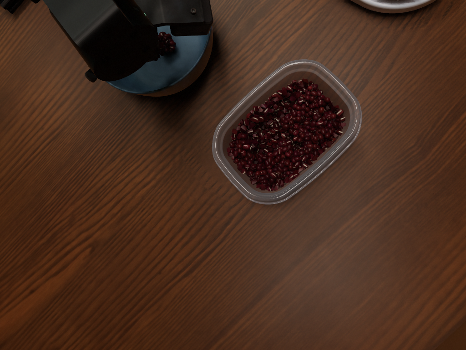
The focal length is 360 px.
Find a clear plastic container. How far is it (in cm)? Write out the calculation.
Pixel: (295, 68)
Edges: (231, 182), (341, 81)
Size in the image = √((341 - 231)² + (182 - 81)²) = 149 px
Real size ≈ 16.0 cm
Distance = focal length · real size / size in the image = 360 · 16.0 / 149 = 38.7 cm
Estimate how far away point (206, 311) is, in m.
0.468
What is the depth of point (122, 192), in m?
0.506
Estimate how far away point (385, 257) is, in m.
0.431
